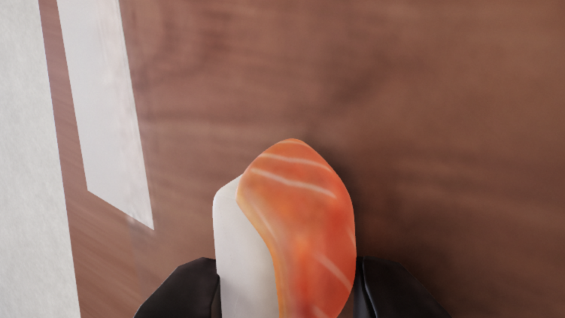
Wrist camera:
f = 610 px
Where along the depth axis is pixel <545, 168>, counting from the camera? About 12.3 centimetres
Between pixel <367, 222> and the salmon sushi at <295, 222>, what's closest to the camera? The salmon sushi at <295, 222>
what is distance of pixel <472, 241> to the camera About 13.8 centimetres
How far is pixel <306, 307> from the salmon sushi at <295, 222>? About 2.1 centimetres
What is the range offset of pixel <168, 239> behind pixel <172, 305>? About 9.3 centimetres
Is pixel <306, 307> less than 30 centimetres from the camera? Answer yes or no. Yes
